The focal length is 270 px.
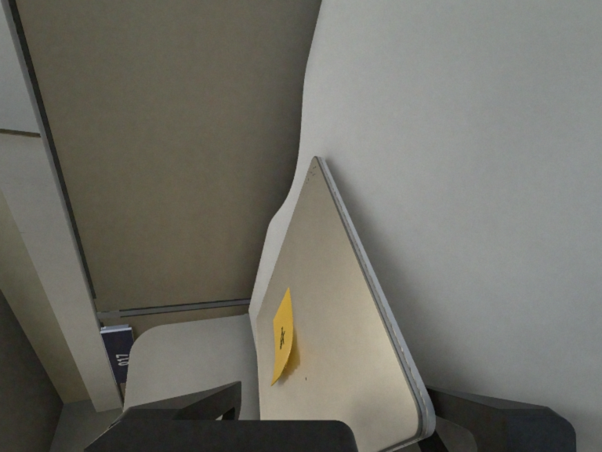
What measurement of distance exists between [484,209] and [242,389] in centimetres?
46.4

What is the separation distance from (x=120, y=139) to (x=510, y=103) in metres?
0.373

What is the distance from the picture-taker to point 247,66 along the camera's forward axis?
0.316 m

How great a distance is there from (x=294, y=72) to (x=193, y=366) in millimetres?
475

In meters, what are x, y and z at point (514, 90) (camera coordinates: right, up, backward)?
(0.088, 0.056, -0.112)

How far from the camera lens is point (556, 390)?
0.321 ft

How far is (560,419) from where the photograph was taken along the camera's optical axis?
80 mm

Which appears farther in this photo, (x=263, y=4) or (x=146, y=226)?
(x=146, y=226)

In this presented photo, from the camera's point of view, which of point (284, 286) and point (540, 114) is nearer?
point (540, 114)

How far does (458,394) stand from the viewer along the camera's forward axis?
0.108 m

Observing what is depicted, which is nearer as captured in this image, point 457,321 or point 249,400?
point 457,321

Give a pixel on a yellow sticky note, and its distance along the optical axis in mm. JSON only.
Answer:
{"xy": [280, 326], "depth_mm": 307}

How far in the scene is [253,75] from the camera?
0.324 metres

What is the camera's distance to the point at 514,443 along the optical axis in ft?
0.260

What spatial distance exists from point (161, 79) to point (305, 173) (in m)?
0.188

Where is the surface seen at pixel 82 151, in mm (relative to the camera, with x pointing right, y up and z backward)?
(-257, 87, -320)

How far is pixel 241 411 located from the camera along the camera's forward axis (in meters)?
0.424

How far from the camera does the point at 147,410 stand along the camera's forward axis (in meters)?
0.082
